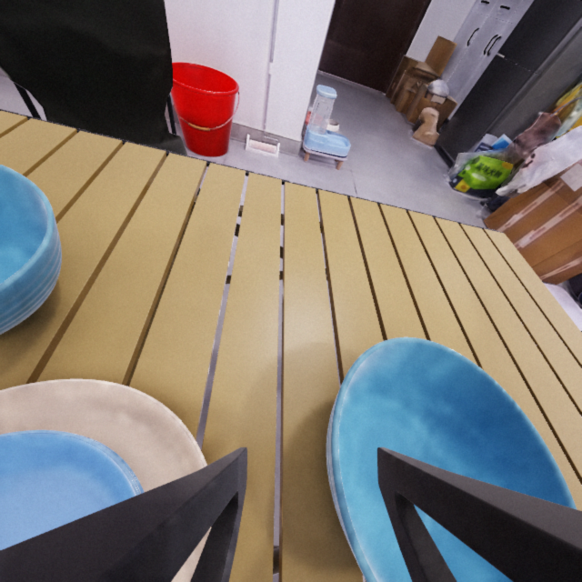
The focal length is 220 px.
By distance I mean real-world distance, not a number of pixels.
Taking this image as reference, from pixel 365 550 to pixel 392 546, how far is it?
1.21 inches

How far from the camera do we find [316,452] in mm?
163

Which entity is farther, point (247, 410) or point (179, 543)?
point (247, 410)

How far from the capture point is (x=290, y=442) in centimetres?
16.2

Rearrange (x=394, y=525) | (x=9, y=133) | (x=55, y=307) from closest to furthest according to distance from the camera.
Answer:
(x=394, y=525) → (x=55, y=307) → (x=9, y=133)

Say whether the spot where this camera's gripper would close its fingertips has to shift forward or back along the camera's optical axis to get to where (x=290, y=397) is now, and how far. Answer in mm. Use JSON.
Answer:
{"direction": "forward", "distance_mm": 91}

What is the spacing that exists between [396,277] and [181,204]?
28.1cm

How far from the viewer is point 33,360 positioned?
152 millimetres

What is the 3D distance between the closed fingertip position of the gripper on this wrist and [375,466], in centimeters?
10.9

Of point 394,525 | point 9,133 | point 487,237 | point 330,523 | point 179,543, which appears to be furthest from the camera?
point 487,237

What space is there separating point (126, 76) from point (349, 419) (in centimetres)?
85.4

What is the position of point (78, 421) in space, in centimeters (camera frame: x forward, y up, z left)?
(14.0, -8.2, 13.3)

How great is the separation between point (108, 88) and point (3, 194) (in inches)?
24.66

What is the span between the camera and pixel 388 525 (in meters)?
0.14

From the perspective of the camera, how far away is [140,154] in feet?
0.98

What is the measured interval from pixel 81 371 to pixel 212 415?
96 millimetres

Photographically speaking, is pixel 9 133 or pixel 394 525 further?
pixel 9 133

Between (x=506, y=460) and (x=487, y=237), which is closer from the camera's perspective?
(x=506, y=460)

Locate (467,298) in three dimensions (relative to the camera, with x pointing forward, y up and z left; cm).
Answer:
(29.8, -1.0, -23.7)

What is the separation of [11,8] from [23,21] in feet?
0.06

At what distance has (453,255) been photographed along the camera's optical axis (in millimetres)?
347

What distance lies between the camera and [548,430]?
0.719 ft

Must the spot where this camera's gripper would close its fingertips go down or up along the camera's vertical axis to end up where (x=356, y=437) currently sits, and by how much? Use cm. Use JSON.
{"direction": "down", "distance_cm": 4.3}

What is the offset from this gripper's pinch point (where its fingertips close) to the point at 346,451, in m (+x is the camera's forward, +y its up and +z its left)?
(0.073, -0.048, -0.032)

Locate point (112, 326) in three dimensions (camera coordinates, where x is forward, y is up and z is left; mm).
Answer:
(176, -28, 141)

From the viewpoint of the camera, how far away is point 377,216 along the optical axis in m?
0.35

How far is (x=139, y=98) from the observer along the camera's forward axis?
581 millimetres
